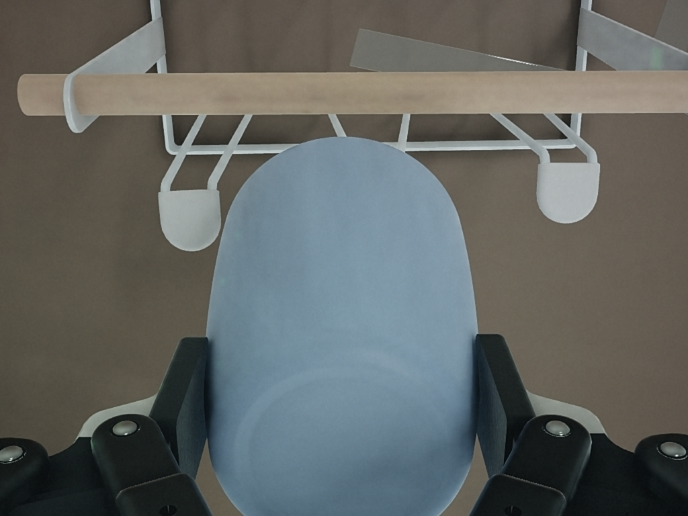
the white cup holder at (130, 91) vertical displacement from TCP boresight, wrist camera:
Up: 4.7 cm
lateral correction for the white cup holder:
Left
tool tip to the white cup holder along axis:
9.9 cm
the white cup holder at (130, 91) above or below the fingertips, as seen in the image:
Above
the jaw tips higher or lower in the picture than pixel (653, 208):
Lower
